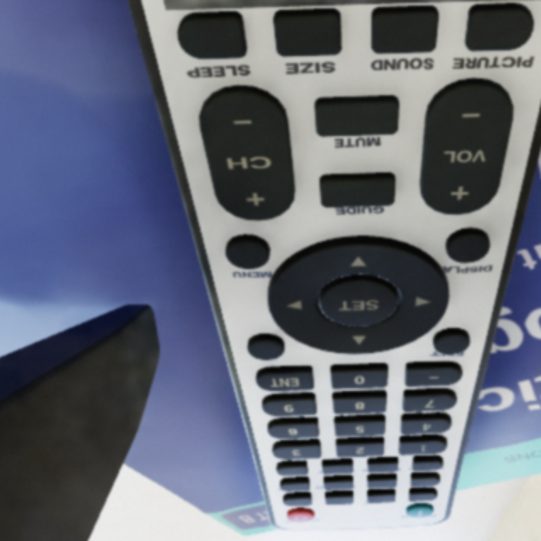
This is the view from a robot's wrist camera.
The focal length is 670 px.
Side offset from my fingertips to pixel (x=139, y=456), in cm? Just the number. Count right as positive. -6.5
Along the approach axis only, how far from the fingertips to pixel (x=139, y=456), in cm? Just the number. 4.9
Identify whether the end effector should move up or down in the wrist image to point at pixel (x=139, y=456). down
